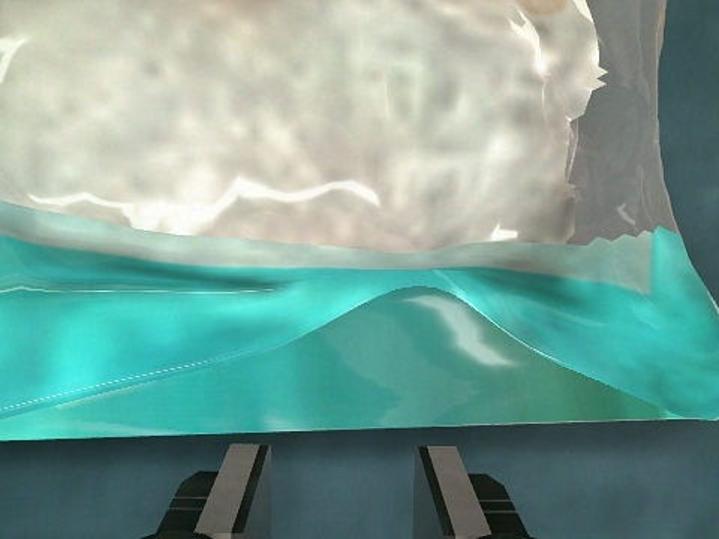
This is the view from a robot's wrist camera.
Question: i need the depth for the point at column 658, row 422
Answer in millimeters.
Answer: 198 mm

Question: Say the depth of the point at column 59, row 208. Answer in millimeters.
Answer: 134 mm

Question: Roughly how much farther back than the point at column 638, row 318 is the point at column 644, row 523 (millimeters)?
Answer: 32 mm

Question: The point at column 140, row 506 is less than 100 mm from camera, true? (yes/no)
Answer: No

